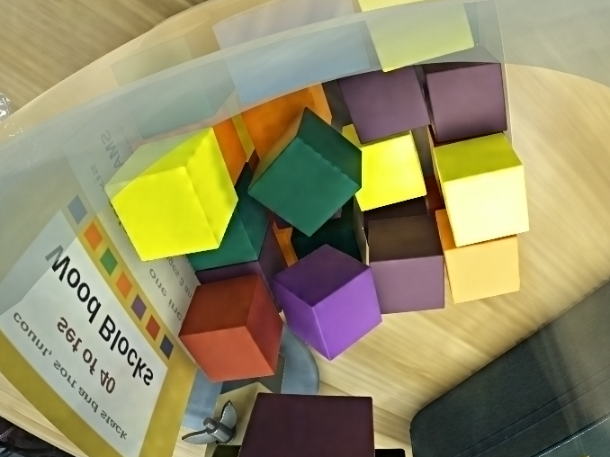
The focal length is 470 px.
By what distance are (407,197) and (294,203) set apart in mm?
47

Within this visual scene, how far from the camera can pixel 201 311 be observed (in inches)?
6.04

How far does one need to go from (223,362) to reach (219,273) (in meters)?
0.031

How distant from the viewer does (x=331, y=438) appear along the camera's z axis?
0.083 metres

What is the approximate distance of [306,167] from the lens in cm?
13.6

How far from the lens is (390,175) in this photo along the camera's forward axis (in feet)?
0.535

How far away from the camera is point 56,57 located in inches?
6.95

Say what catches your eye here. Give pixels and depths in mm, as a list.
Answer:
- red block [234,347]: 147 mm
- green block [297,185]: 140 mm
- yellow block [474,205]: 137 mm
- dark purple block [282,453]: 79 mm
- plum block [396,276]: 156 mm
- light orange block [488,273]: 151 mm

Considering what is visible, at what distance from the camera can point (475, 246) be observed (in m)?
0.146

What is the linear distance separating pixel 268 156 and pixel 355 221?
0.055m

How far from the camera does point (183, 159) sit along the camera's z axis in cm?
11.5

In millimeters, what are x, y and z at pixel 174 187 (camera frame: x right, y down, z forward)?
(-33, -10, 114)

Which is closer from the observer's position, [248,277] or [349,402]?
[349,402]

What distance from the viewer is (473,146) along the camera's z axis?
0.146m

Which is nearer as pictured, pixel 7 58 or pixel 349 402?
pixel 349 402

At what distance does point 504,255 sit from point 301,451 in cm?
10.0

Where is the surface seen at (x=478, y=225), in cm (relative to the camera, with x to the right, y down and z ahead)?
(5.4, -0.1, 14.1)

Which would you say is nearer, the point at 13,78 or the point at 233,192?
the point at 233,192
